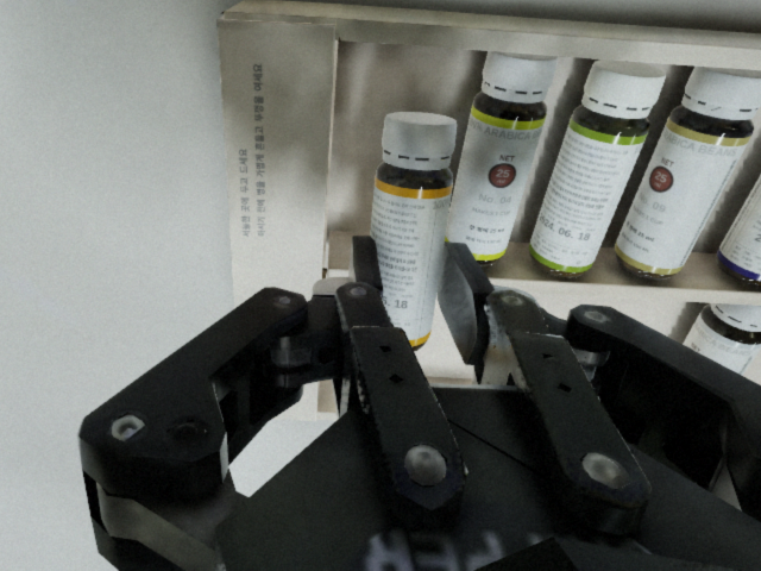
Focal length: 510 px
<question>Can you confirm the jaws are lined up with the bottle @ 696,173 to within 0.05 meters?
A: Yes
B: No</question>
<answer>B</answer>
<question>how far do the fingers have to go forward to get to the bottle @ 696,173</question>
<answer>0.011 meters</answer>
